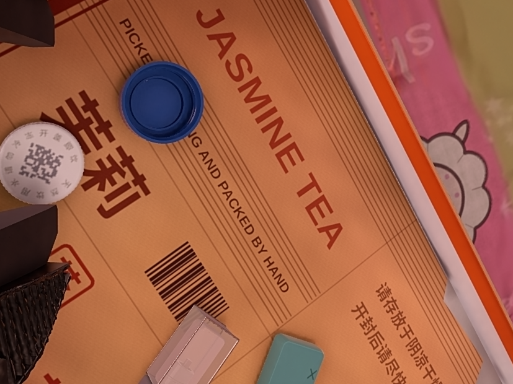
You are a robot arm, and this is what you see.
Question: I'd like to know the width of the blue bottle cap located at (150,90).
Answer: 3.3 centimeters

Question: i need the depth for the white bottle cap located at (36,172)
Answer: 22.1 centimeters

